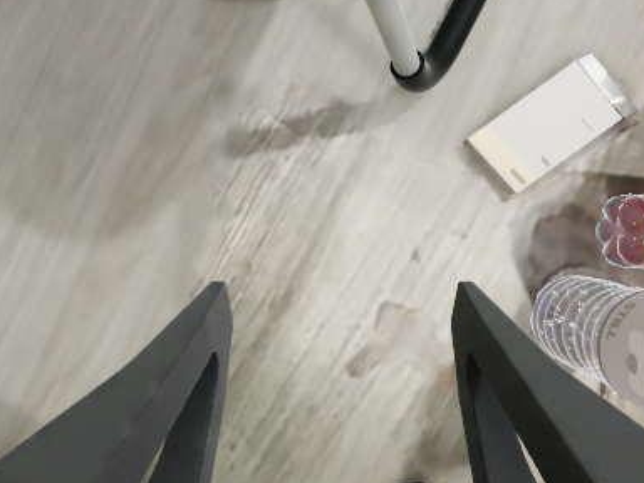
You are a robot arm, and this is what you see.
the small white carton at x=572, y=99 camera range ... 0.34 meters
farther from lens, the point at x=492, y=428 or the point at x=292, y=123 ... the point at x=292, y=123
the point at x=467, y=235 camera depth ... 0.37 meters
the point at x=592, y=138 or the point at x=524, y=379 in front ... the point at x=524, y=379
direct distance the small white carton at x=572, y=99–the point at x=619, y=86 ... 0.05 meters
the point at x=619, y=86 range from camera ... 0.36 meters
point-to-point distance the point at x=467, y=235–the point at x=592, y=138 ... 0.11 meters
